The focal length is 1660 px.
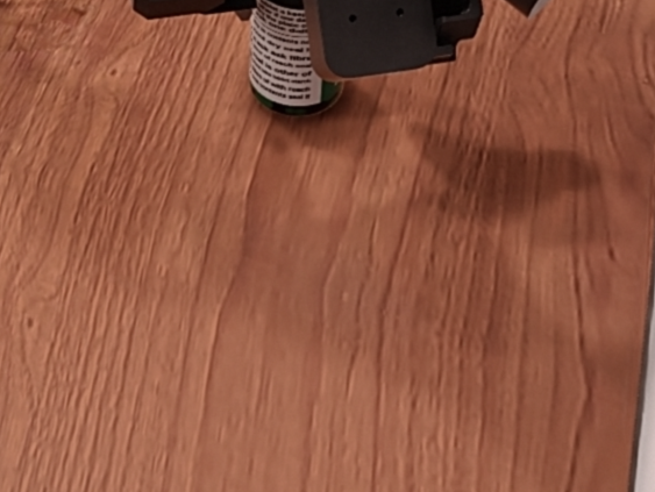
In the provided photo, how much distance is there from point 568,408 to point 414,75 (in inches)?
8.85

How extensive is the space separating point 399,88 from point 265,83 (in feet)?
0.25

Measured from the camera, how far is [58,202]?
80.8 cm

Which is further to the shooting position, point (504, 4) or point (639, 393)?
point (504, 4)

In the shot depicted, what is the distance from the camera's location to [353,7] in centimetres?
68.0

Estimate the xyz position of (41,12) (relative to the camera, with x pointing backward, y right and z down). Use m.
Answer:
(-0.901, -0.155, -0.127)

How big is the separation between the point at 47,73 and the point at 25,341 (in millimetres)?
179

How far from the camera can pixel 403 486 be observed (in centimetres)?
70.9

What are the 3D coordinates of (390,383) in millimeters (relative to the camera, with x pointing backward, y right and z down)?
(-745, 28, 62)

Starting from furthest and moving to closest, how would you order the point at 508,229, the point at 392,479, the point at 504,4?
1. the point at 504,4
2. the point at 508,229
3. the point at 392,479

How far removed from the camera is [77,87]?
863 mm

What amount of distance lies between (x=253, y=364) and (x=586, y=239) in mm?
181

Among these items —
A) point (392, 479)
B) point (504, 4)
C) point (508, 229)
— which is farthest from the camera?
point (504, 4)

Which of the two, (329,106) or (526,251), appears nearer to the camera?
(526,251)

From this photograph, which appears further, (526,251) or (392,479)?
(526,251)

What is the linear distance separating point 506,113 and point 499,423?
20.0 centimetres

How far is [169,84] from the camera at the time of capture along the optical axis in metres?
0.87

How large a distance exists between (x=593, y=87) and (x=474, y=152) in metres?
0.09

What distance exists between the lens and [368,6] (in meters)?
0.68

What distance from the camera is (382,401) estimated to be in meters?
0.74

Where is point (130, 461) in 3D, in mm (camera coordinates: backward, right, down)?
(-710, -84, 92)

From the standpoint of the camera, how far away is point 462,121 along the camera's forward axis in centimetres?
86.1

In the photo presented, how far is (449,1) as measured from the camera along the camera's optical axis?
708 millimetres
